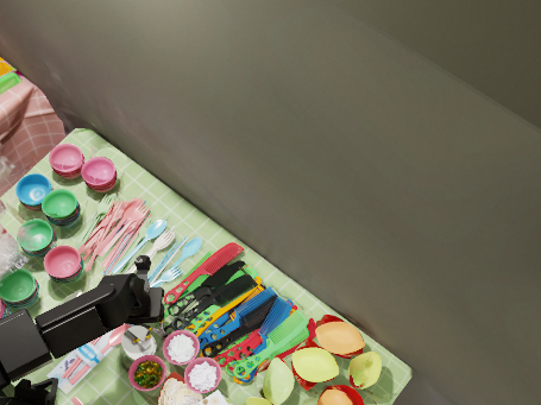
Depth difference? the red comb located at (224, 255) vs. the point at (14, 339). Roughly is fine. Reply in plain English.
My estimate is 0.4 m.

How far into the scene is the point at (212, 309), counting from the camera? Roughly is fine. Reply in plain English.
The depth is 1.7 m.

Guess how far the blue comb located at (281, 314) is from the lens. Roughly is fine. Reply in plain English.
Roughly 1.6 m.

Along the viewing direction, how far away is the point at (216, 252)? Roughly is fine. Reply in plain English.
Roughly 1.7 m from the viewpoint.

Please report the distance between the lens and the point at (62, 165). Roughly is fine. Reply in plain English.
Its depth is about 1.8 m.

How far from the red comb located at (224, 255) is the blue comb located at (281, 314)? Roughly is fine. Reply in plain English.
About 0.2 m, straight-line.

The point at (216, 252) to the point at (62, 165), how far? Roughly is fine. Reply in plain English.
Approximately 0.4 m.

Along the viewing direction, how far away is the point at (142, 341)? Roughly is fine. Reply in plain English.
Its depth is about 1.6 m.

